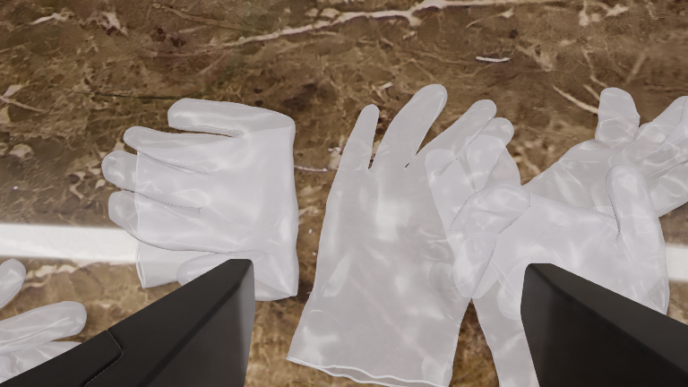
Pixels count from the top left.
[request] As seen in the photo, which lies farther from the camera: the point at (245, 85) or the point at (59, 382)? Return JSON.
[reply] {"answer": "point at (245, 85)"}
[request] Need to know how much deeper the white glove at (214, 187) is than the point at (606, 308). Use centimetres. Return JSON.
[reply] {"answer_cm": 33.8}
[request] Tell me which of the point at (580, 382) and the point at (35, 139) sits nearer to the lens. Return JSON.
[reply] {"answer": "point at (580, 382)"}
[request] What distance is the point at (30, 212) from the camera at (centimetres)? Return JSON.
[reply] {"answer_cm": 42.9}
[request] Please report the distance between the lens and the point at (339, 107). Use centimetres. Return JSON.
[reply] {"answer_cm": 47.1}
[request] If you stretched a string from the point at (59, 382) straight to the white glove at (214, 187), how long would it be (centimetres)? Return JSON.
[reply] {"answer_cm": 36.7}
